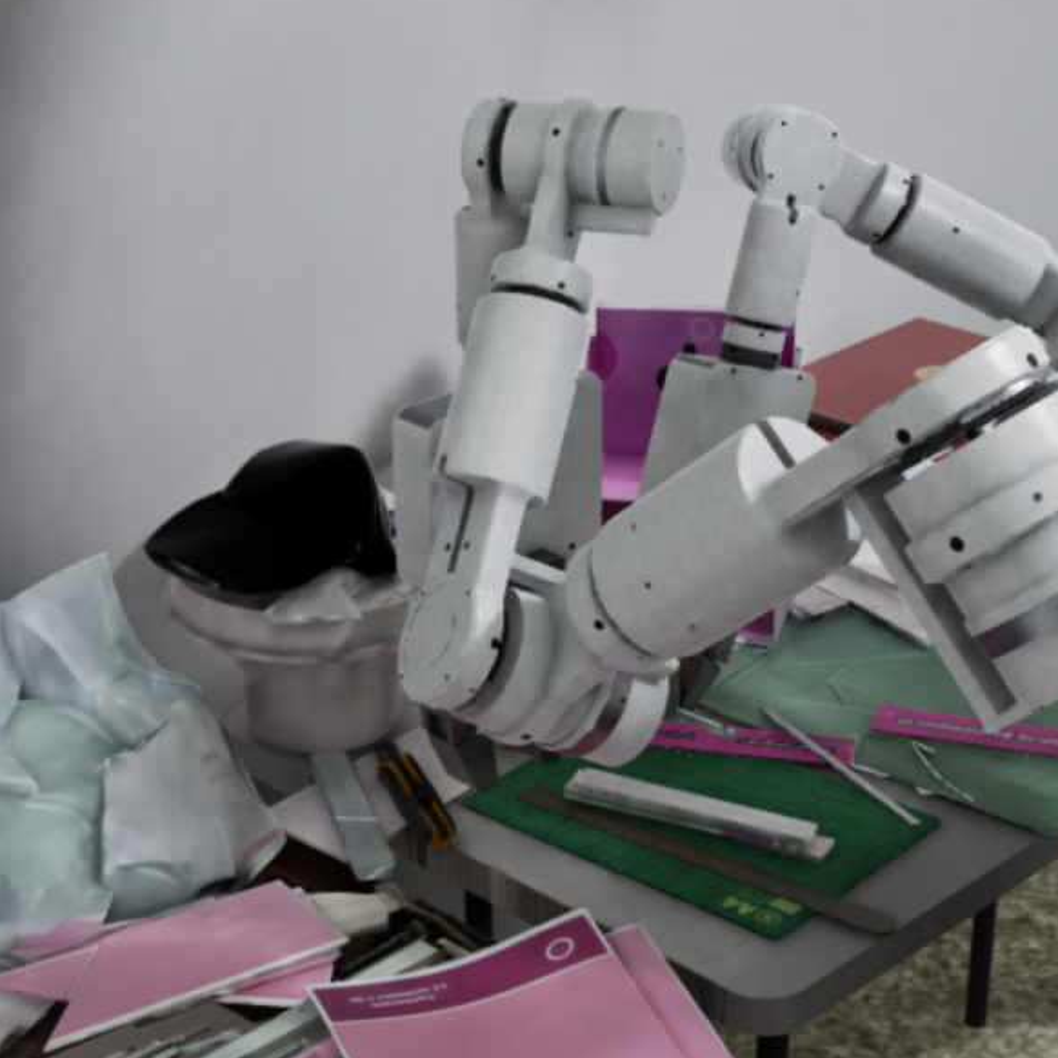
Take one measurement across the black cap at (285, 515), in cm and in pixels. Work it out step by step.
Actual span ≈ 19.5 cm
Edges: (147, 538), (385, 500)
Span in the image = sqrt((385 - 147)^2 + (538 - 500)^2) = 241 px
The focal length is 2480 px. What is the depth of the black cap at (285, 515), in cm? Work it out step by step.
Depth = focal length * actual span / span in the image = 2480 * 19.5 / 241 = 200.7 cm
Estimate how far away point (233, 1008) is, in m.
1.82
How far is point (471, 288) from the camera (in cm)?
161.2
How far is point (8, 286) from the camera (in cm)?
197.8
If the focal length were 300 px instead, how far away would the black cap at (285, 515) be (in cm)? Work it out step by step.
Depth = focal length * actual span / span in the image = 300 * 19.5 / 241 = 24.3 cm
